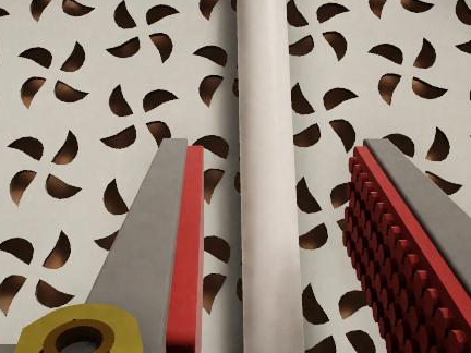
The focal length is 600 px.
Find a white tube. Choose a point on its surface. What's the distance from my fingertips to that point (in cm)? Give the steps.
Where the fingertips would meet: pixel (275, 201), depth ≈ 11.4 cm
White tube: pixel (282, 318), depth ≈ 11.8 cm
Forward = object depth - fingertip depth = 11.8 - 11.4 = 0.4 cm
Right of the fingertips ≈ 0.2 cm
Down from the fingertips ≈ 2.3 cm
Distance = √(forward² + right² + down²) = √(0.4² + 0.2² + 2.3²) = 2.3 cm
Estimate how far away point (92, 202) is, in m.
0.139
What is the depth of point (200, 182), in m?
0.096
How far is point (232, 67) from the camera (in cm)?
15.1
